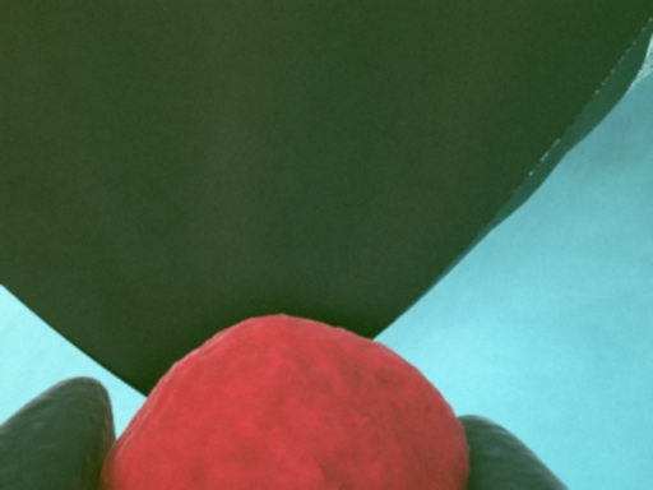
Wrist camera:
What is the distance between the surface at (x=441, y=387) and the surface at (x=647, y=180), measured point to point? ~9.0 cm
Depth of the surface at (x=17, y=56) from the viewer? ~8.2 cm
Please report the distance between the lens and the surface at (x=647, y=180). ~24.3 cm
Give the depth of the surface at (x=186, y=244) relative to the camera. ~7.6 cm
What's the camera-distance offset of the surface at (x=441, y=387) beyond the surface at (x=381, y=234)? ~15.7 cm
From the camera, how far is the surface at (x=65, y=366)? ~34.0 cm
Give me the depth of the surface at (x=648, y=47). ~10.2 cm
